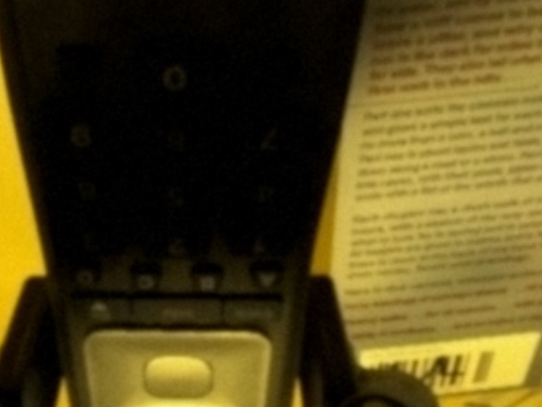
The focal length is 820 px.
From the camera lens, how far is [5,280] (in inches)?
10.52

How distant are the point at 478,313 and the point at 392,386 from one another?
0.431ft

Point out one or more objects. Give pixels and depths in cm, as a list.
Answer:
- black remote control [162, 15]: 10.0 cm

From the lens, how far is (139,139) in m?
0.110

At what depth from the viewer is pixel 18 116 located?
0.112m

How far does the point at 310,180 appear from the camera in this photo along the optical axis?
120 millimetres

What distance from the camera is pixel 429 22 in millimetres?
182

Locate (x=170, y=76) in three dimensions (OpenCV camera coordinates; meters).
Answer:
(-0.013, -0.016, 0.104)

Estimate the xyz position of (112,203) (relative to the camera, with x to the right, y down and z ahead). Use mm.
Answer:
(-23, 0, 118)

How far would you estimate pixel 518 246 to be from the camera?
238 mm

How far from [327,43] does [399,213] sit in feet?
0.405

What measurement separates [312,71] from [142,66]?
2.2 cm

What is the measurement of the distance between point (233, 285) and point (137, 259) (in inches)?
0.65

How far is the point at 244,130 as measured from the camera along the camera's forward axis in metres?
0.110

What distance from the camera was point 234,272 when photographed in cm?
13.2
